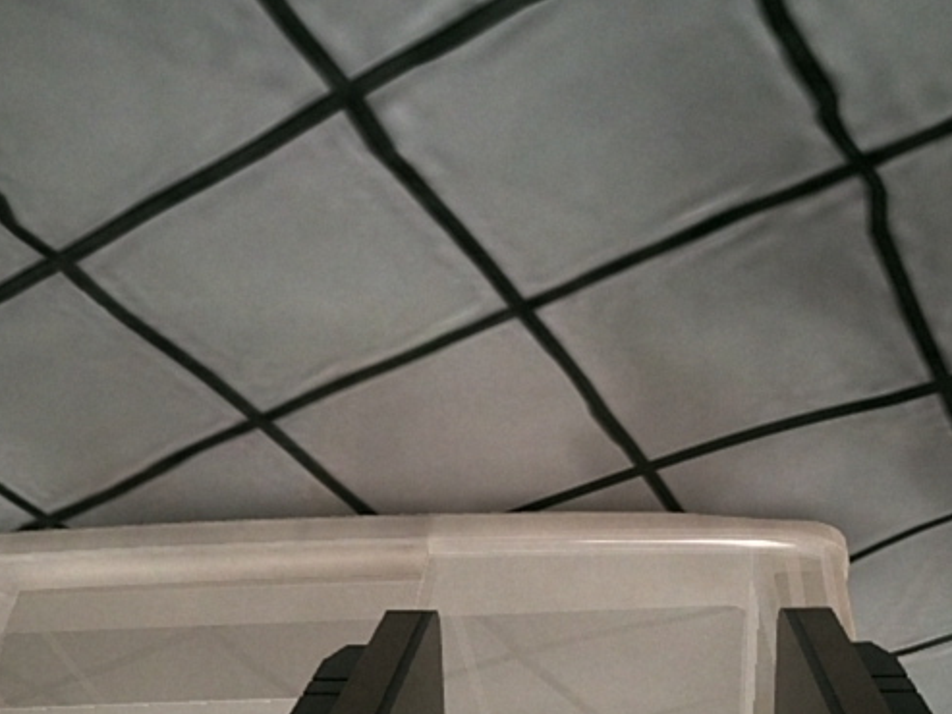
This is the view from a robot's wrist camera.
Are you pointing at the spot at <624, 350> closely enough that the miss is under 2 cm? Return a boolean. False
With depth held fixed, what translation aligns the gripper with the spot at <41, 450>? Report lengths in centimetres. Round it. Use signs: + is left and down. 9, -2
In the direction the gripper is pointing, how far off is the spot at <624, 350>? Report lengths in centimetres. Round it. 2
How much farther forward along the gripper's pointing direction is the spot at <41, 450> than the fingertips? Report lengths in centimetres. Round it. 3
